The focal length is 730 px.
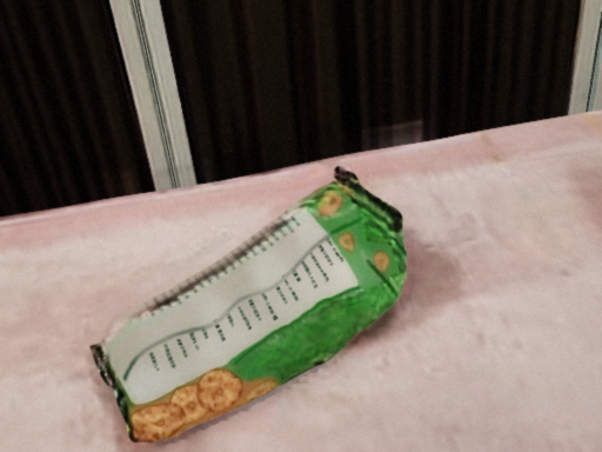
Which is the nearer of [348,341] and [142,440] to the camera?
[142,440]

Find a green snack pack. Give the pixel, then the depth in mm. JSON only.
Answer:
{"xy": [306, 253], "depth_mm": 462}

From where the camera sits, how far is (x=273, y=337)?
0.416m

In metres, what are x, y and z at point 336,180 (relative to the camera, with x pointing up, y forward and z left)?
(0.034, 0.552, -0.027)

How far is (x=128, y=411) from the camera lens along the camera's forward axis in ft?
1.305

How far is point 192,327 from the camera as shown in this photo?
42.1 cm

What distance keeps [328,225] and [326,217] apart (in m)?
0.010

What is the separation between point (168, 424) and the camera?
1.255 feet

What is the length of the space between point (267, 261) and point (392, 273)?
0.078m

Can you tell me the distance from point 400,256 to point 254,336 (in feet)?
0.380

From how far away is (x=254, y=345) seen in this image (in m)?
0.411

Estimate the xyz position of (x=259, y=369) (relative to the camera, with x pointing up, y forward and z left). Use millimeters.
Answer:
(-79, 404, 23)

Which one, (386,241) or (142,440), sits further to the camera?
(386,241)

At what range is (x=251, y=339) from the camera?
413 millimetres

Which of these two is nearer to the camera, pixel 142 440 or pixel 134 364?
pixel 142 440

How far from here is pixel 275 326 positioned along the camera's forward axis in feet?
1.376

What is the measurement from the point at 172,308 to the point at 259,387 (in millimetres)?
76

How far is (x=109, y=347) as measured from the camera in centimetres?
43.5
